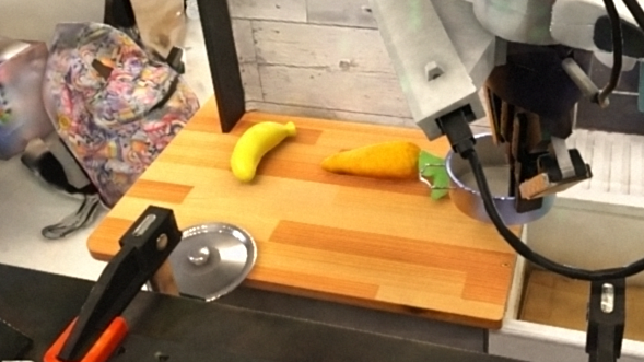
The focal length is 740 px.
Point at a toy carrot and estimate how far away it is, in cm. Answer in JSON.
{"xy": [378, 165], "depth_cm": 72.9}
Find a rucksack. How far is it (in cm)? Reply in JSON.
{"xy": [113, 80], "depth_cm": 175.4}
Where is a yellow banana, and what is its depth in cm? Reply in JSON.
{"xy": [249, 140], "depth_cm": 76.7}
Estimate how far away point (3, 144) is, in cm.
181.8
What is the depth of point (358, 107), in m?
0.823
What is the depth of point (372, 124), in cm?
82.9
